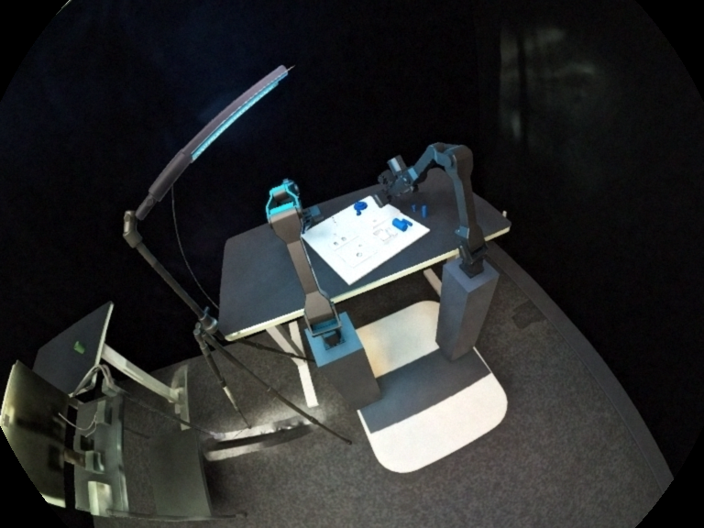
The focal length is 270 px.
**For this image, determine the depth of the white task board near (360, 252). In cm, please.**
96.5

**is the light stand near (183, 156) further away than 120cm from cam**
no

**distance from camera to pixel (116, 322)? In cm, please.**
158.7

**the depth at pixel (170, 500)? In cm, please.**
78.5

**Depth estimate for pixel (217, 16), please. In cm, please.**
77.4

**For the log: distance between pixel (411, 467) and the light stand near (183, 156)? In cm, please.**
132.3

